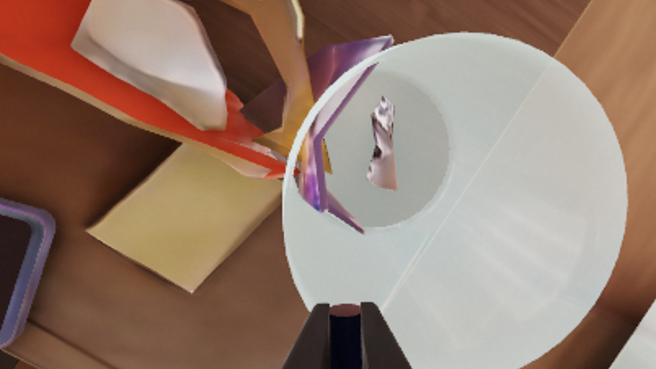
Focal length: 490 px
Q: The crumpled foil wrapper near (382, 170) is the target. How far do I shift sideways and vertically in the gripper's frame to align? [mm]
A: The gripper should go 24 mm to the right and 58 mm down.
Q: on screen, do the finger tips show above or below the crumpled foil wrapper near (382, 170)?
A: The finger tips appear below the crumpled foil wrapper near (382, 170) in the picture.
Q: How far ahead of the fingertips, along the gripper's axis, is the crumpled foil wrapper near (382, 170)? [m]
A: About 0.169 m along the axis.
